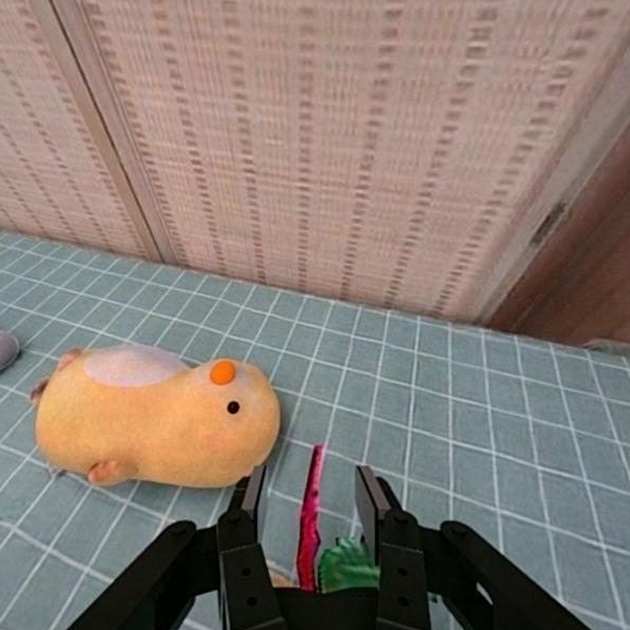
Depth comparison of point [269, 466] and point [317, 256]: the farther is point [317, 256].
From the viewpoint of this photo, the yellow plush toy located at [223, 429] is 22.4 centimeters away.
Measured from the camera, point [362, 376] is 35.2 centimeters away.
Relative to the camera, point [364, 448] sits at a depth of 30.3 centimeters.
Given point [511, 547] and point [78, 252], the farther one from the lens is point [78, 252].
